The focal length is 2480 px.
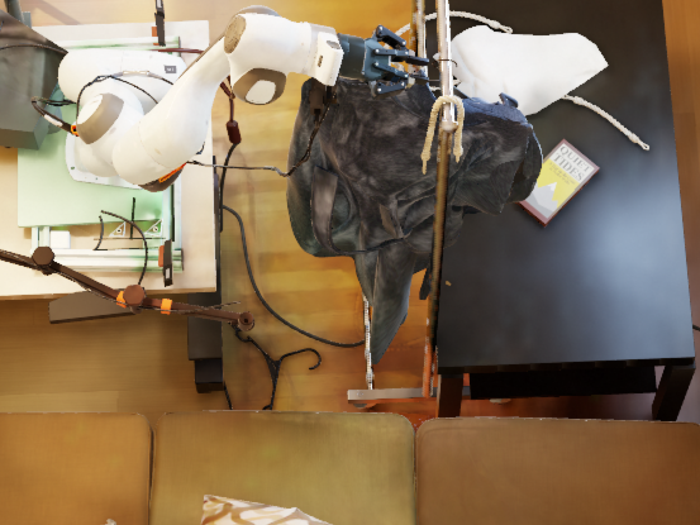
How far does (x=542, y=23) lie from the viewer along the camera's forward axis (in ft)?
18.483

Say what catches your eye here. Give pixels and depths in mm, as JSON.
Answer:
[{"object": "book", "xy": [557, 182], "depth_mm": 5464}, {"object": "rope", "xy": [438, 103], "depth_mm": 4238}, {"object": "clothes rack", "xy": [385, 395], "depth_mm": 5667}]

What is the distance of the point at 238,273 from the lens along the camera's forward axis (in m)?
5.899

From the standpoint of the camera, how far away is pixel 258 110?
19.874 ft

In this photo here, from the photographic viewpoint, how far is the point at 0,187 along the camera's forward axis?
5.196 meters

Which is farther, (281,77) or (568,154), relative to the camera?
(568,154)

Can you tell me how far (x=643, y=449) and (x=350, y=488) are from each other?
0.630 meters

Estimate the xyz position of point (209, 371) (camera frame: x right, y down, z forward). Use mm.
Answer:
(-324, 251, 5725)

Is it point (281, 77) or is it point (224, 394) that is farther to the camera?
point (224, 394)

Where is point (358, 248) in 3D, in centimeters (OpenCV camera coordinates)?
(1.8, -2.9, 507.0)

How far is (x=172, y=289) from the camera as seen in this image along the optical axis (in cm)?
510.8

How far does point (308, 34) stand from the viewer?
4205 millimetres

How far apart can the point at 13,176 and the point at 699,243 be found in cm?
170.5

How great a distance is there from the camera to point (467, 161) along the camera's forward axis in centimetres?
456.8

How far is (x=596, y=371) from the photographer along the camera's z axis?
556.5 cm

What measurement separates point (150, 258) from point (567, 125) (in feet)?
3.411

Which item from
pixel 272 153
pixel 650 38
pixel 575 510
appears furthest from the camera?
pixel 272 153

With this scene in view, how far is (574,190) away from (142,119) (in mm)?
1348
